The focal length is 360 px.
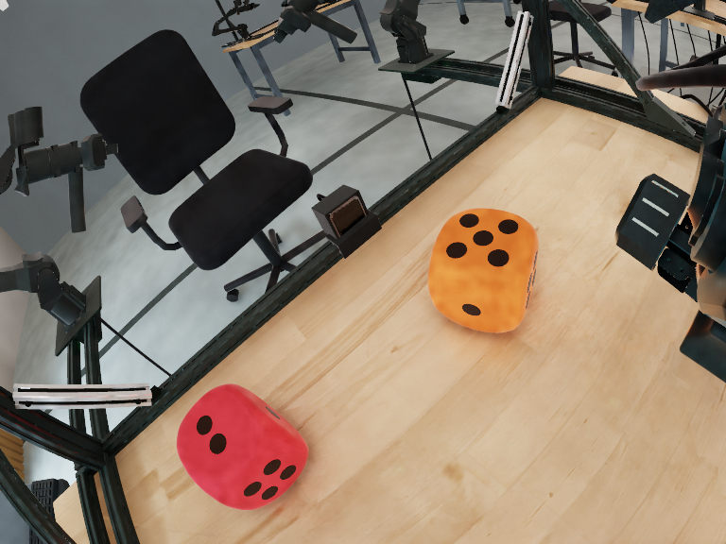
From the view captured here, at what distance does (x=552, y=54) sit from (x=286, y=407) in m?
0.629

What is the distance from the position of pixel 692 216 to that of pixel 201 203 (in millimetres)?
1321

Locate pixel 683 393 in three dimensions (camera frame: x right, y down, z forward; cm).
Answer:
(26.3, 10.0, 19.5)

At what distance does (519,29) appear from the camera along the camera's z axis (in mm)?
416

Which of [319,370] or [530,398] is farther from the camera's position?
[319,370]

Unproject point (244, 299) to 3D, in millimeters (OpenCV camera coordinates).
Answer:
(-539, 127, 1554)

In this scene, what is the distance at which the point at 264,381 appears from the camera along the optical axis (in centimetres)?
34.3

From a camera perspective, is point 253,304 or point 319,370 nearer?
point 319,370

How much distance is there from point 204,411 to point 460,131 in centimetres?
197.6

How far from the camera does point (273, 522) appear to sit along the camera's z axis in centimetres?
24.5

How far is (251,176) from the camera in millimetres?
1169

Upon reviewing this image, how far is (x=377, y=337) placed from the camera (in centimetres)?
33.4

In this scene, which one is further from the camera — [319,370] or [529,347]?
[319,370]

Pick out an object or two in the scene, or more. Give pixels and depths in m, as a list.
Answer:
- large red die (228, 461): 0.211 m
- black office chair (155, 85): 1.009 m
- large orange die (462, 275): 0.252 m

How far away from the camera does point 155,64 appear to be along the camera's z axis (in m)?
0.977

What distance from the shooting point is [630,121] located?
0.403 m

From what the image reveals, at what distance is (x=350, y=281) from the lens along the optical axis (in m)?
0.390

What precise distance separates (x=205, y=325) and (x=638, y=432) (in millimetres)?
1643
